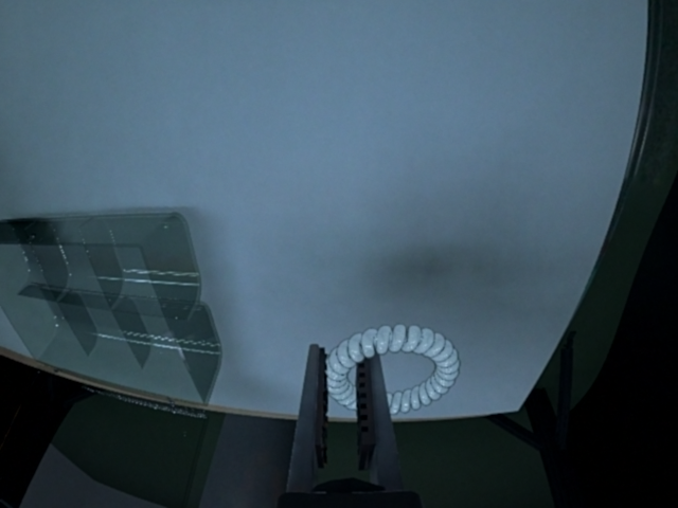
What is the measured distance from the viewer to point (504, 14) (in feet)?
0.361

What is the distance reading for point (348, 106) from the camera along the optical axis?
0.457 feet

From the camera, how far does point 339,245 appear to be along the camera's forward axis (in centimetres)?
17.7

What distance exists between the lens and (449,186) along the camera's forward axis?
156mm

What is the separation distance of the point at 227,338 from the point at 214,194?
0.106m

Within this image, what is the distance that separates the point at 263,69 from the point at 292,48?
1.6 cm

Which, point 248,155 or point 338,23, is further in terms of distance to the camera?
point 248,155

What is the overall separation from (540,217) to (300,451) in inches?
6.36

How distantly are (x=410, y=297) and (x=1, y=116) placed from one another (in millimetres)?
303

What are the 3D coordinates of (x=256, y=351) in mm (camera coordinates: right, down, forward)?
(-58, 69, 226)

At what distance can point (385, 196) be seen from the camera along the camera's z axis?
0.161 meters

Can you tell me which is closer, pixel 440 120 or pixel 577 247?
pixel 440 120

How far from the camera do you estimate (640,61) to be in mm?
107

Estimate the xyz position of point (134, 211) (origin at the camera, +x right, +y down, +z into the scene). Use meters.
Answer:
(-0.119, -0.025, 0.172)

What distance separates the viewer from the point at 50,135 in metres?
0.146

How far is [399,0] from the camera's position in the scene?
0.369 feet

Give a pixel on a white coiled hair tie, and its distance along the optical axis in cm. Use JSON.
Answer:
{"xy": [425, 340], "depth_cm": 10.4}
